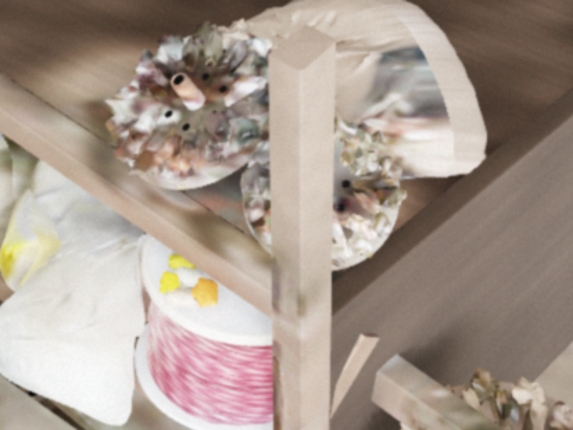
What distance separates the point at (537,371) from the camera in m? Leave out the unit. 1.394
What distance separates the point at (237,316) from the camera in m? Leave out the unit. 1.015
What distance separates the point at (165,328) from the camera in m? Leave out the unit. 1.042
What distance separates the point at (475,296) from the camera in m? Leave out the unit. 1.164
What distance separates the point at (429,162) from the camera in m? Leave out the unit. 1.052
